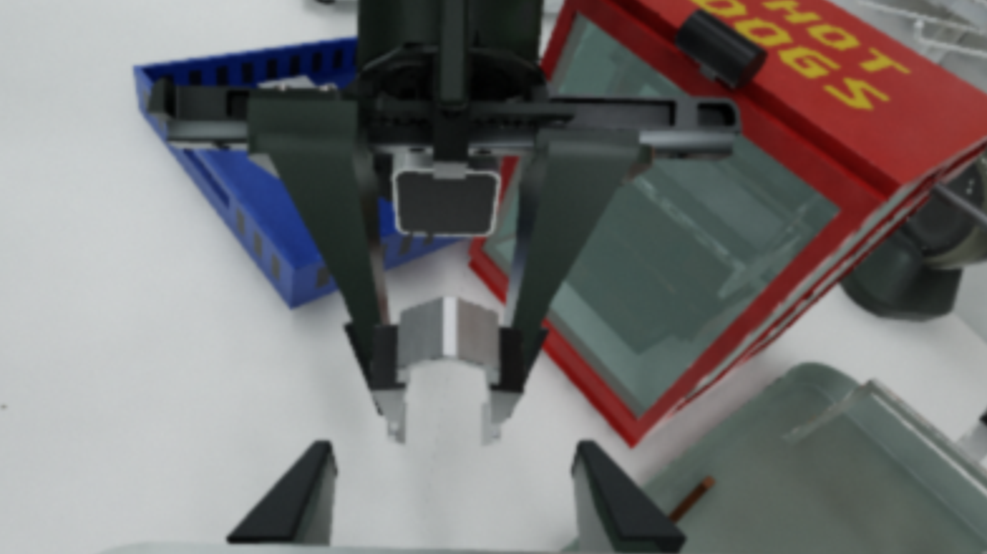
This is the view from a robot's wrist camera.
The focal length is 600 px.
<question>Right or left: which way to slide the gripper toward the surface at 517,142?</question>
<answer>right</answer>
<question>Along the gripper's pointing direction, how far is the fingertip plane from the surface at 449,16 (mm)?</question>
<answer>92</answer>
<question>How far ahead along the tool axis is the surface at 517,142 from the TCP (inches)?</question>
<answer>3.8</answer>
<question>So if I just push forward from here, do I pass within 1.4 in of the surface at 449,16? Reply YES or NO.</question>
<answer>NO.</answer>
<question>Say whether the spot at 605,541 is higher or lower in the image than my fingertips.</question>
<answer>Lower.</answer>
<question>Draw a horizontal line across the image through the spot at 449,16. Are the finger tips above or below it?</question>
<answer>Below.</answer>
